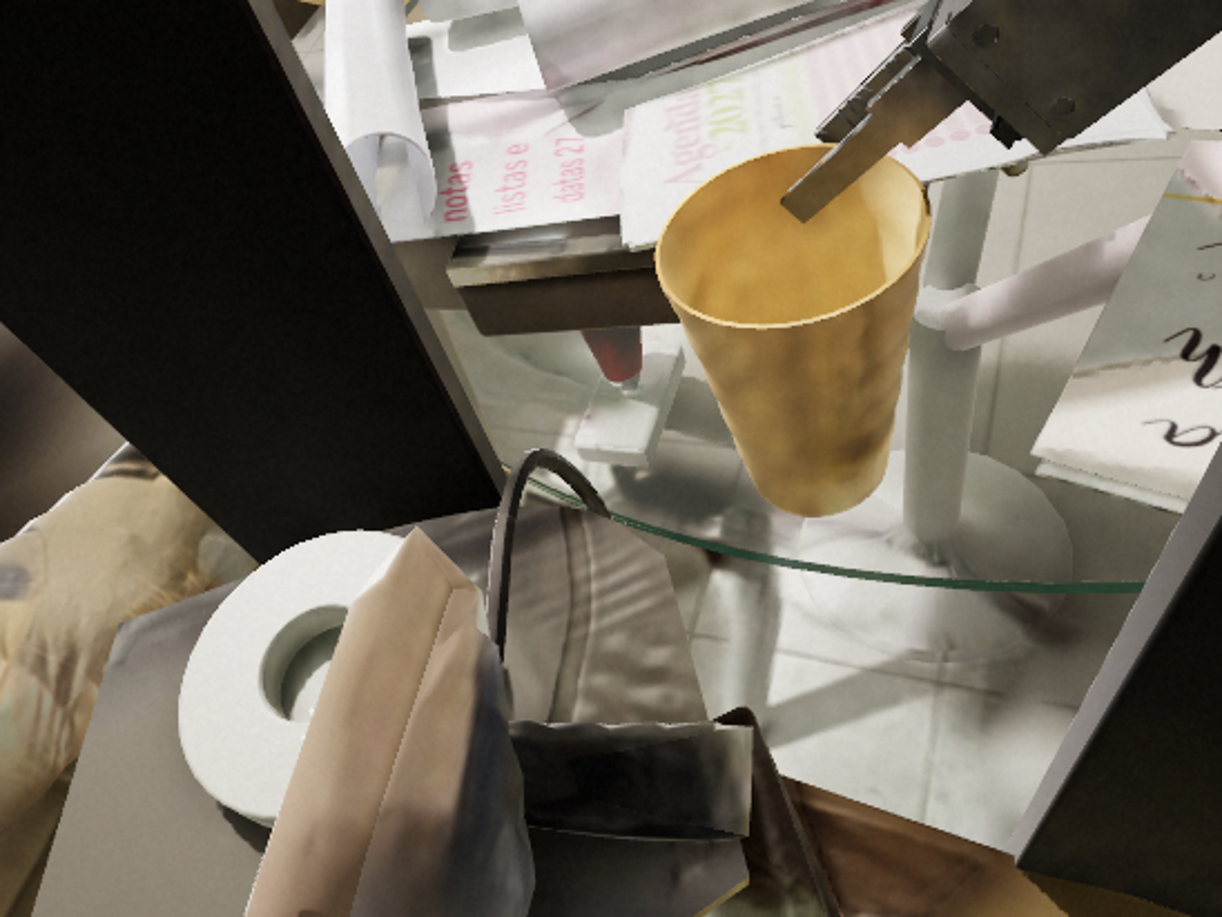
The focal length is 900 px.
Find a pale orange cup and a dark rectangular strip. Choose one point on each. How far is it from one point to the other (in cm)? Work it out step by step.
Pale orange cup: at (765, 311), depth ≈ 38.4 cm
Dark rectangular strip: at (565, 786), depth ≈ 16.3 cm
Difference in the image plane ≈ 17.2 cm
Depth difference = 38.4 - 16.3 = 22.1 cm
Straight-line distance = √(difference in the image plane² + depth difference²) = √(17.2² + 22.1²) = 28.0 cm
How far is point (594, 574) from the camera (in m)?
0.23
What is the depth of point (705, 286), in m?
0.36
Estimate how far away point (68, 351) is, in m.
0.24
